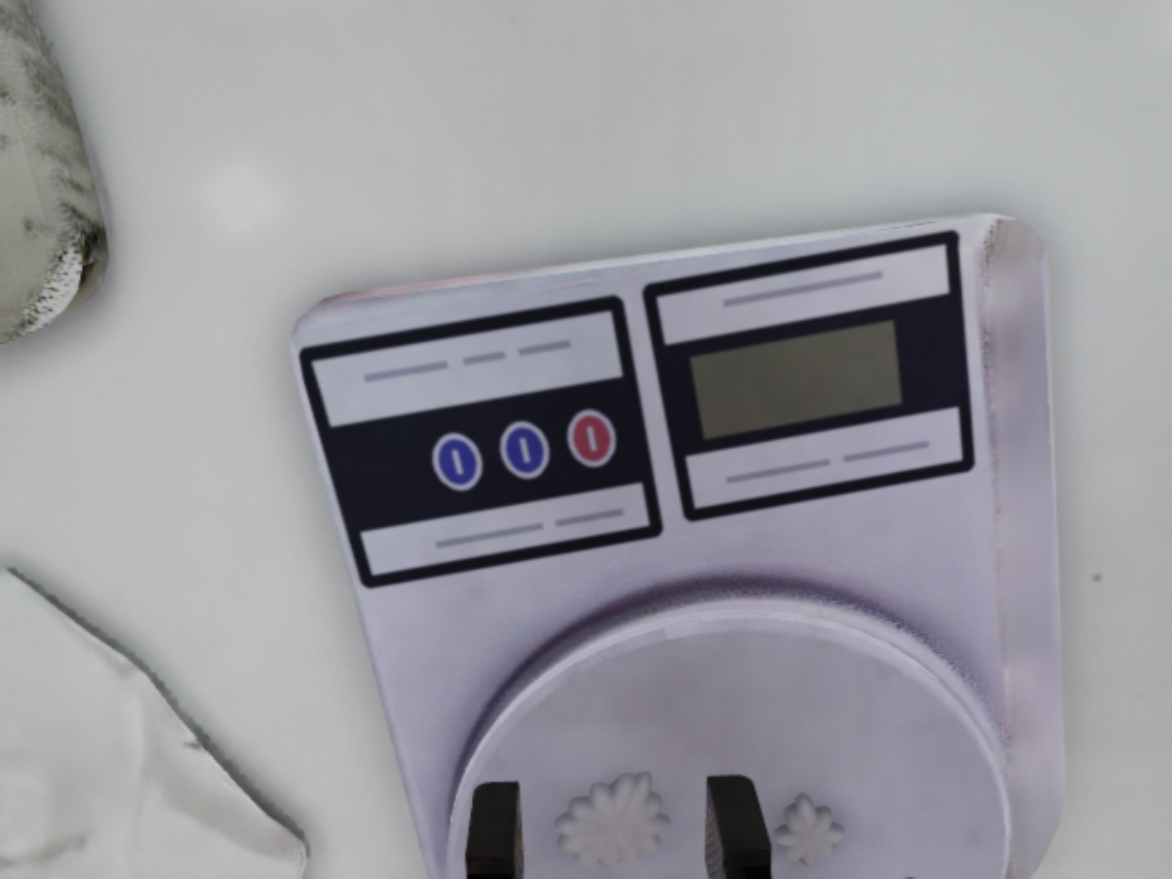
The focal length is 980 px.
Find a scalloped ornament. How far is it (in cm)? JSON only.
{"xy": [605, 832], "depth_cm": 23.0}
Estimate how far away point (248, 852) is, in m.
0.262
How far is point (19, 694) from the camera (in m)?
0.248
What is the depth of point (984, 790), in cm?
23.2
